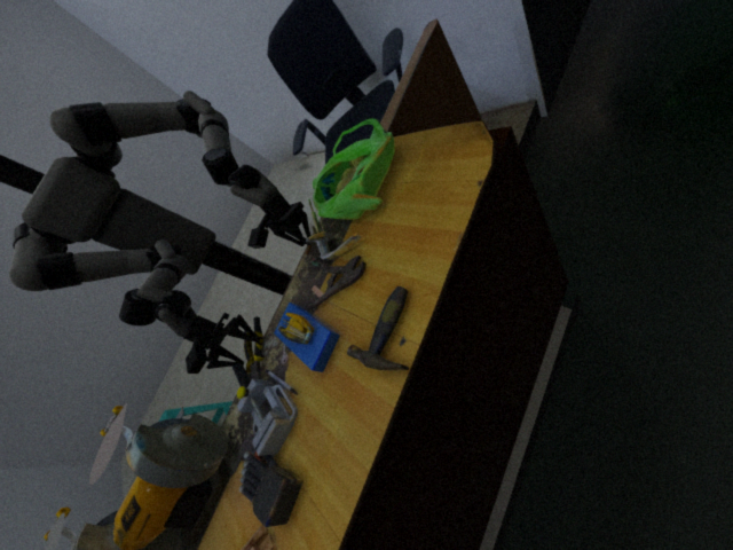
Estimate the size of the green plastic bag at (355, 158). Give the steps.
Actual span ≈ 24.0 cm
Opposite edges: (340, 218), (365, 120)
Span in pixels = sqrt((365 - 340)^2 + (218 - 120)^2) = 101 px
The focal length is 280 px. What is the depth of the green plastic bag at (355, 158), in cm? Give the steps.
Distance from the camera = focal length * actual span / span in pixels = 280 * 24.0 / 101 = 66.5 cm
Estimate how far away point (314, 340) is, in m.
0.544
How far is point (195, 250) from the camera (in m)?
0.949
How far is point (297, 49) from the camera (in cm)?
141.8
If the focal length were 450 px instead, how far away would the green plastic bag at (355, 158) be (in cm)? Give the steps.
Distance from the camera = focal length * actual span / span in pixels = 450 * 24.0 / 101 = 106.9 cm
